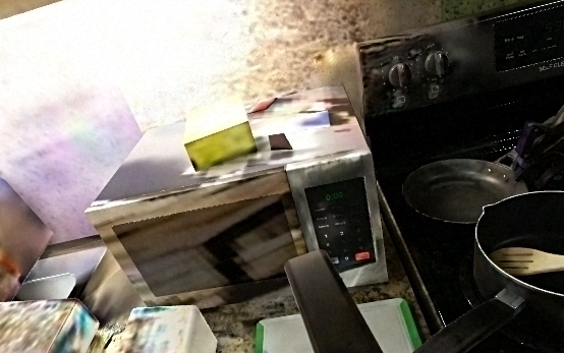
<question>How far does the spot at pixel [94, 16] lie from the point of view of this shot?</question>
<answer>The depth is 812 mm.</answer>
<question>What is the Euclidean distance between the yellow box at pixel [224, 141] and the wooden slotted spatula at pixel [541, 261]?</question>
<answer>Estimated: 502 mm.</answer>
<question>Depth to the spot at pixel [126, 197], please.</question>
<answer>611 mm.</answer>
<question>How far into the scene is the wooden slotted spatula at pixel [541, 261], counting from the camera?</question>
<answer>The wooden slotted spatula at pixel [541, 261] sits about 533 mm away.</answer>
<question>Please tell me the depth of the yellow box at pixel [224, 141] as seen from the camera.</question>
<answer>It's 616 mm away.</answer>
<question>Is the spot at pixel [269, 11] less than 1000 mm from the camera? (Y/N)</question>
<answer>Y.</answer>
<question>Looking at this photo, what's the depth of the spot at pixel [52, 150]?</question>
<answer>The spot at pixel [52, 150] sits about 968 mm away.</answer>
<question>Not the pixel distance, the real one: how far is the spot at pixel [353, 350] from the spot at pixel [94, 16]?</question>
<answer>876 mm or so.</answer>
